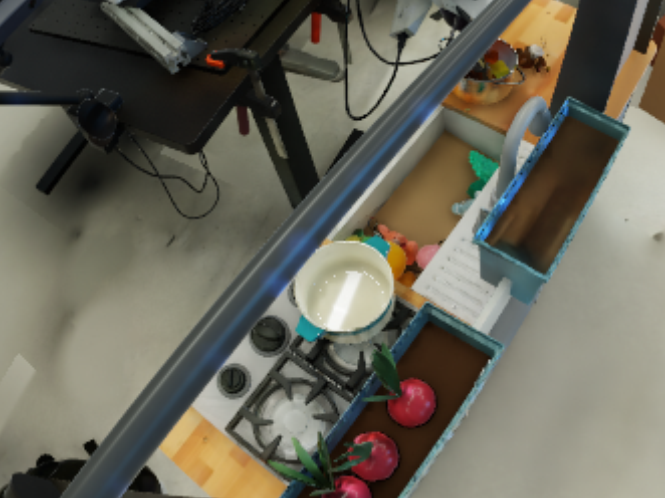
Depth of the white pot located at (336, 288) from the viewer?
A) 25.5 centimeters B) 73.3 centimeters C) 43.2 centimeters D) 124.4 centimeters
B
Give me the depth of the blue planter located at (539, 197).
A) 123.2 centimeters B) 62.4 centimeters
B
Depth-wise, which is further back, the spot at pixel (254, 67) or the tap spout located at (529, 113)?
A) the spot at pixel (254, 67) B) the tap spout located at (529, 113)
A
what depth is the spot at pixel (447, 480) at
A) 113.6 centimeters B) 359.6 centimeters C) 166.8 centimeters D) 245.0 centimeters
A
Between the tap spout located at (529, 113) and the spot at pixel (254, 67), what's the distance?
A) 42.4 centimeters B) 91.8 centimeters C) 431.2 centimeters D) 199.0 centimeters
A
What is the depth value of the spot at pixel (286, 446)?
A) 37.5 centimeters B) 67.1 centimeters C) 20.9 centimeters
B
